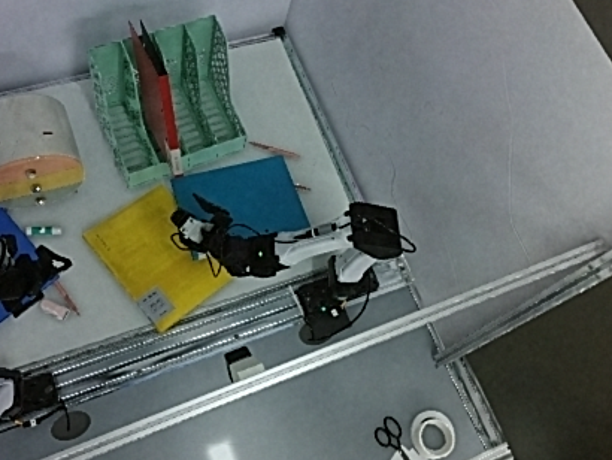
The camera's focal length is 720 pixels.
Query: Tell me how far into the scene the white round drawer box near x=39, y=144 sits, measured from the camera. (in meters)
Result: 1.56
Query: How far is the red folder near x=151, y=79 from me, looking through this camera in meters?
Result: 1.61
Query: is the spot at pixel x=175, y=441 closer than 0.8 m to the camera
Write 1 for yes and 0 for no.
Result: 0
Query: How much further away from here is the spot at pixel x=260, y=153 than the spot at pixel x=163, y=451 in meters?
Result: 0.33
